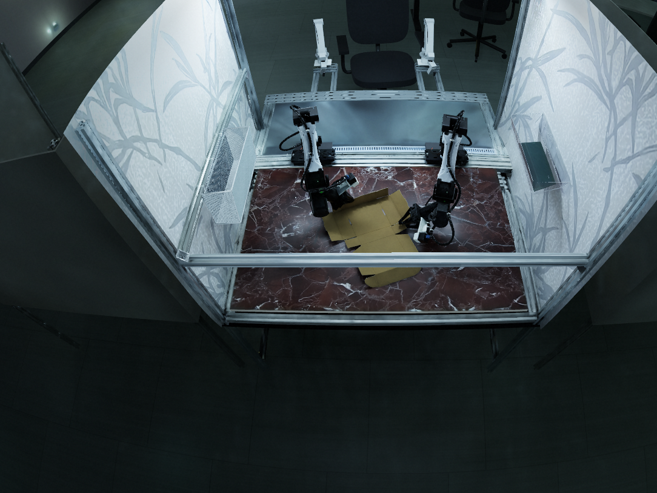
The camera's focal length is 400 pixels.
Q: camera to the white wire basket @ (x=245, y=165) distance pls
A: 1.41 m, roughly.
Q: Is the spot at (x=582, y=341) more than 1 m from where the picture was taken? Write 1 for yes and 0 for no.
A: 1
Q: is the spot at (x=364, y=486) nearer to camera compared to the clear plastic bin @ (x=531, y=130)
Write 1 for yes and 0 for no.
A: 0
